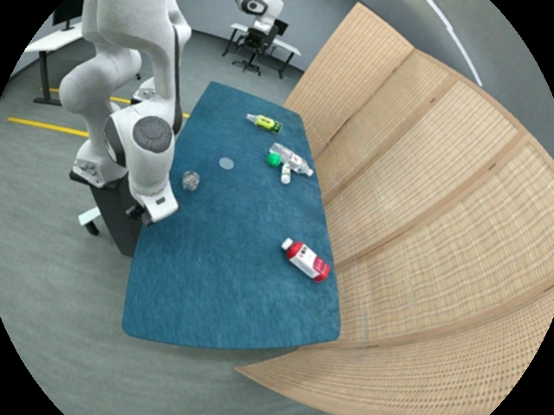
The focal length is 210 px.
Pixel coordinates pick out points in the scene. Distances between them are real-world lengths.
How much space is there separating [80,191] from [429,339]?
7.105 feet

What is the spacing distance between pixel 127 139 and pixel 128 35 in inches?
6.50

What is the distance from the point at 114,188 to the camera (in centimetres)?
49.9

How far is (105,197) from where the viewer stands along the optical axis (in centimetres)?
55.2

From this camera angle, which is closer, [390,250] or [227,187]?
[227,187]

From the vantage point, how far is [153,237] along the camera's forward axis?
520mm

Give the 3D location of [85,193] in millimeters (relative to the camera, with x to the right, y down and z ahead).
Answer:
(-1397, -104, 1029)

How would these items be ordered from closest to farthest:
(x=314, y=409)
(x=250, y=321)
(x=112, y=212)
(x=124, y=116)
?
(x=124, y=116), (x=250, y=321), (x=112, y=212), (x=314, y=409)

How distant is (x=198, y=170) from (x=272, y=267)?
0.442 m

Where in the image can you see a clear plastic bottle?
[293,159]

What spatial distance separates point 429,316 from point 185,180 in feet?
3.448

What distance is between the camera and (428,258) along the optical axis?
684 millimetres

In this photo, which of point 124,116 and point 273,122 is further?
point 273,122

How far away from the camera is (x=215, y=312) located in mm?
494

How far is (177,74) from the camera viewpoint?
0.971ft

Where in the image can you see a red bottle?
(298, 253)

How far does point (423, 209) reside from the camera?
781mm

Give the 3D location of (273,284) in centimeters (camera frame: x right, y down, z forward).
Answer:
(-1.2, 24.5, 62.5)

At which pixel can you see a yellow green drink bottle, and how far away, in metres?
(267, 125), 1.042 metres

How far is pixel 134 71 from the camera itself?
350 millimetres
